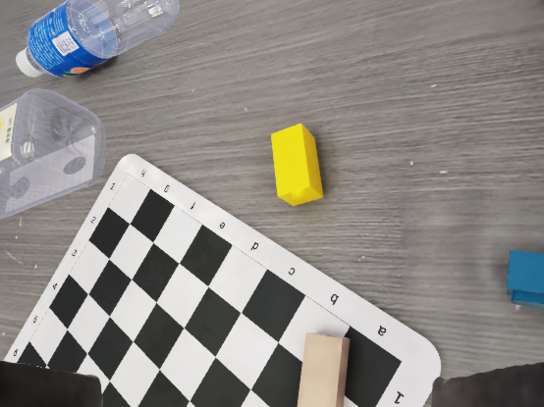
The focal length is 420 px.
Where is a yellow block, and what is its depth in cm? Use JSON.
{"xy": [299, 157], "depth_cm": 29.0}
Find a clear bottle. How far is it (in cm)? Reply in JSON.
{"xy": [49, 50], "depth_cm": 43.0}
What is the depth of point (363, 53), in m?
0.320
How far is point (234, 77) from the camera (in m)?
0.374
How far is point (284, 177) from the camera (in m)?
0.291
